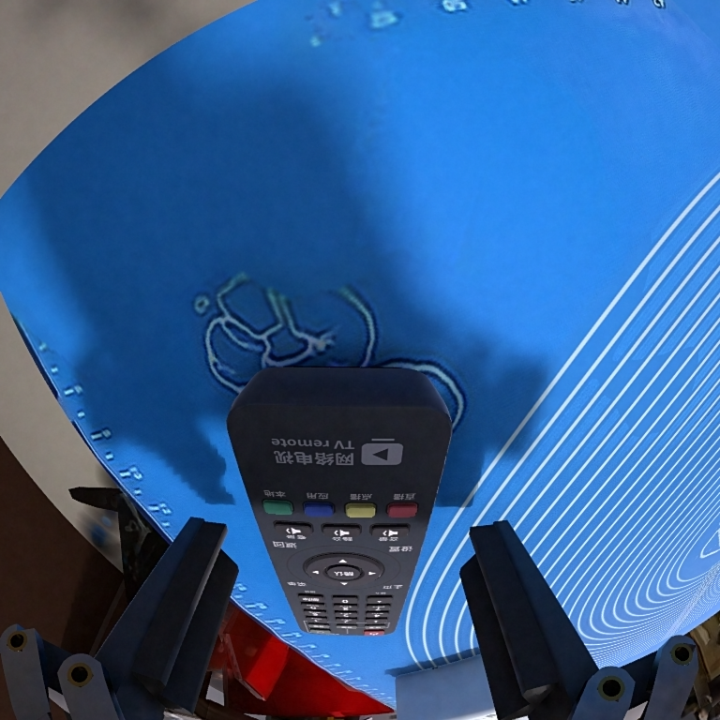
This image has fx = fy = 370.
Exercise: find the lateral displacement from the fingertips to the point at [304, 629]. -> 2.4 cm left
Work out where to send the fingers, relative to themselves, to reach the point at [322, 622]. -> 1.4 cm left / 7.0 cm down / 0.9 cm forward
Estimate how much forward motion is left before the fingertips draw even with the point at [356, 625]. -> 0.9 cm
